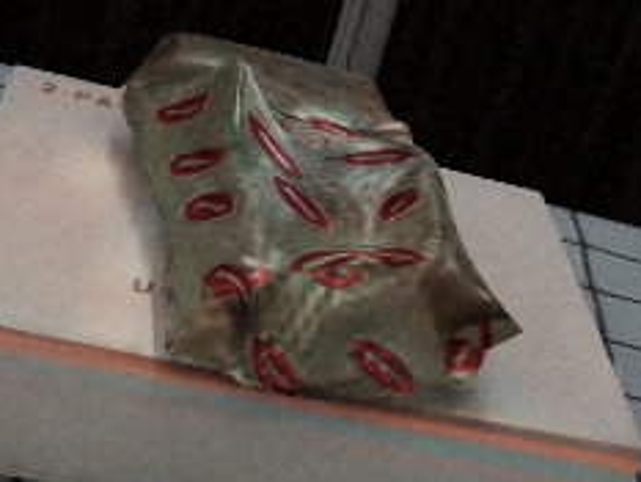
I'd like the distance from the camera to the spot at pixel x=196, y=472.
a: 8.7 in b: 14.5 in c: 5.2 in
b
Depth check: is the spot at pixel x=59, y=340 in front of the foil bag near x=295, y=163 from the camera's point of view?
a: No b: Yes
b
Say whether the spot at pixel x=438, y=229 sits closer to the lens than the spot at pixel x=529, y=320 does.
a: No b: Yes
b
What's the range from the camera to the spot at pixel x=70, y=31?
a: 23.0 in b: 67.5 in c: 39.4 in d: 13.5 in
c
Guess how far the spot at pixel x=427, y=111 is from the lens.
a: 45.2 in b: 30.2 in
a
